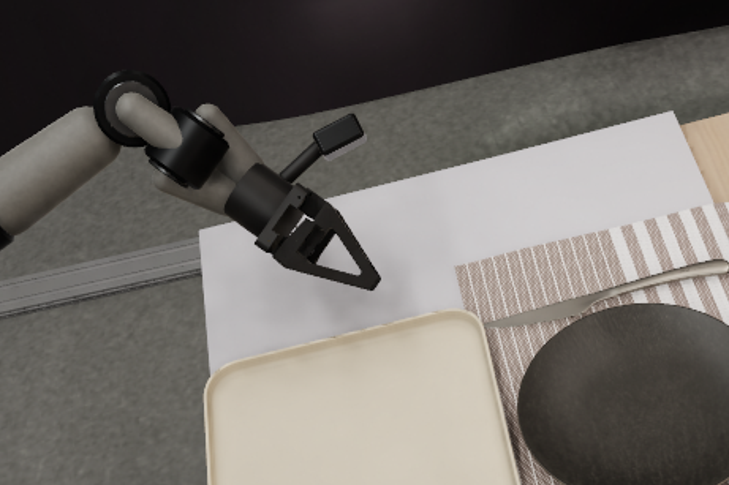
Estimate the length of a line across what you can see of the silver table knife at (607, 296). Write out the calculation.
Actual size: about 22.0 cm
Edges: (495, 328), (728, 263)
Apparent size = sqrt((728 - 495)^2 + (328 - 263)^2) = 242 px
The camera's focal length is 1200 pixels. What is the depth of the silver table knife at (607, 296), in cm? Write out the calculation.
Depth = focal length * actual size / apparent size = 1200 * 22.0 / 242 = 109.1 cm
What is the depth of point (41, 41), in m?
2.181
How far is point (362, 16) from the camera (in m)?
2.157
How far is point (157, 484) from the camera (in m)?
1.856
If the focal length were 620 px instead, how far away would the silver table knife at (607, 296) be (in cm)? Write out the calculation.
Depth = focal length * actual size / apparent size = 620 * 22.0 / 242 = 56.4 cm
